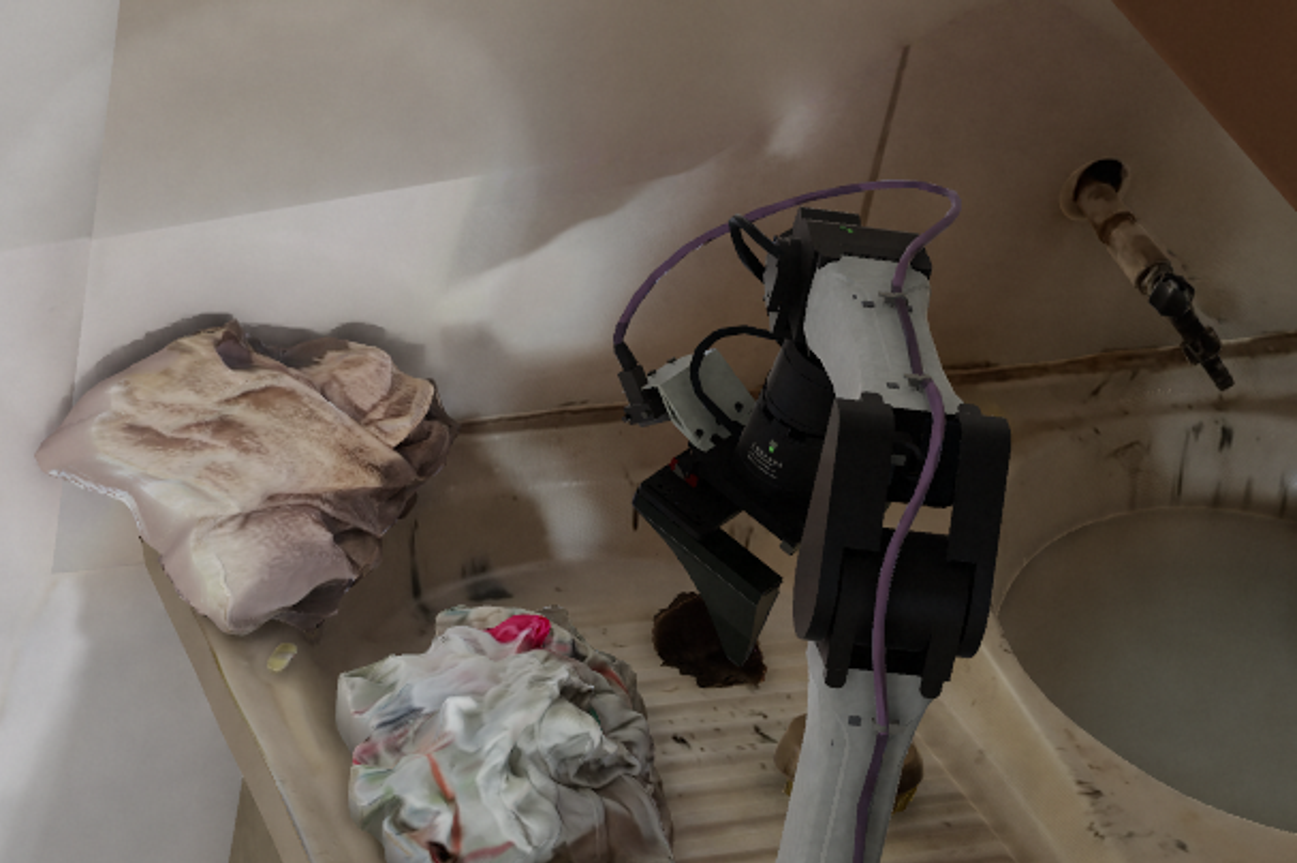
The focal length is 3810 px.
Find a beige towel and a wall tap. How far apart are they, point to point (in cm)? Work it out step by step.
Beige towel: at (270, 441), depth ~ 242.9 cm
Wall tap: at (1101, 197), depth ~ 265.3 cm
Offset in the image plane ~ 59.4 cm
Depth offset = 265.3 - 242.9 = 22.4 cm
Total distance = sqrt(offset in the image plane**2 + depth offset**2) = sqrt(59.4**2 + 22.4**2) = 63.5 cm
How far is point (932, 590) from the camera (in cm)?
194.3
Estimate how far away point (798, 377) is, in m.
2.180
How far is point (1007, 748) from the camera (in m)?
2.539
